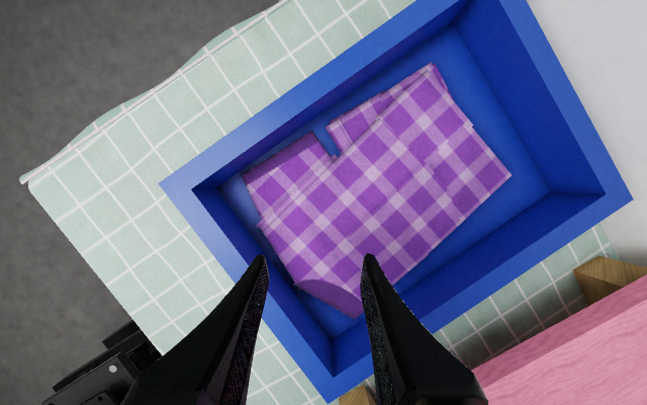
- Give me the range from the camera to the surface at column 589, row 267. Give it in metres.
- The camera is 0.294 metres from the surface at column 589, row 267.
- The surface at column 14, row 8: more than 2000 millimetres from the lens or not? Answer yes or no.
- No
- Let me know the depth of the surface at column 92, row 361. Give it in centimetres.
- Roughly 81.1 centimetres.
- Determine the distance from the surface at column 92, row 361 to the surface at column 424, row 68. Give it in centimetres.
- Just about 129.7 centimetres.
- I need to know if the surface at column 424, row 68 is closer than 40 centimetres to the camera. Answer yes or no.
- Yes
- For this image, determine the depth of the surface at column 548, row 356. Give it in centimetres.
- 21.7 centimetres from the camera.
